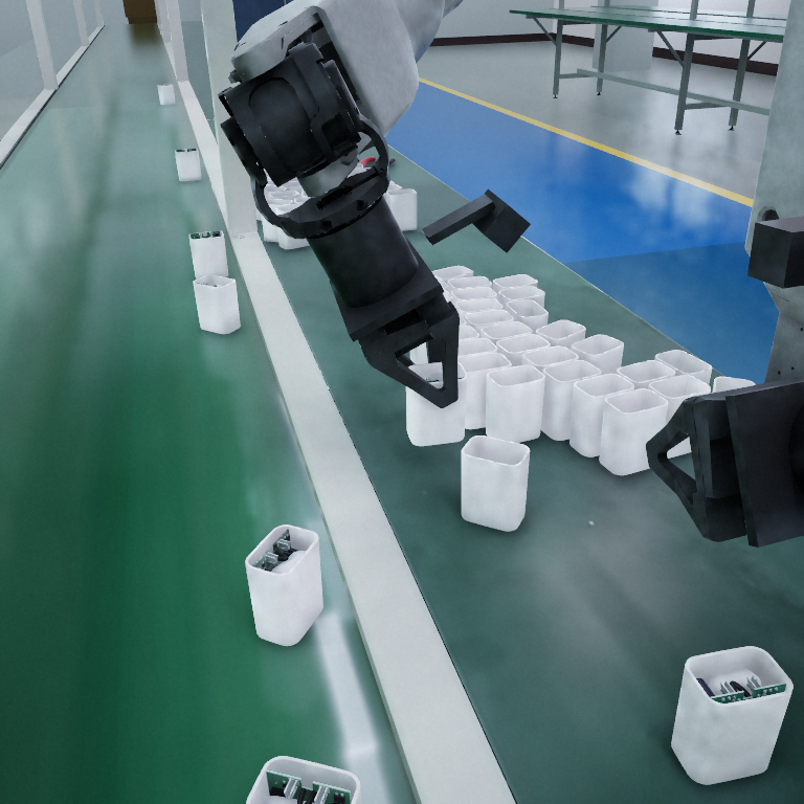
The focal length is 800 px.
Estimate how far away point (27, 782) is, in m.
0.390
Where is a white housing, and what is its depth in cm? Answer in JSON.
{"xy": [449, 425], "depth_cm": 59.1}
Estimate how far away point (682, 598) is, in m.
0.486
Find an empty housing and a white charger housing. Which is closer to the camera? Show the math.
Empty housing: at (622, 445), depth ~ 58.9 cm
White charger housing: at (274, 599), depth ~ 44.8 cm
Compare the depths: 44.8 < 58.9
Closer: white charger housing
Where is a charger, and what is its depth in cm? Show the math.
Location: (194, 172)
Edge pixels: (186, 148), (190, 180)
Span in pixels = sqrt((190 - 186)**2 + (180 - 148)**2) = 32 px
Actual span ~ 6.2 cm
Depth = focal length * actual span / span in pixels = 800 * 6.2 / 32 = 155.0 cm
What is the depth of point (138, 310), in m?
0.938
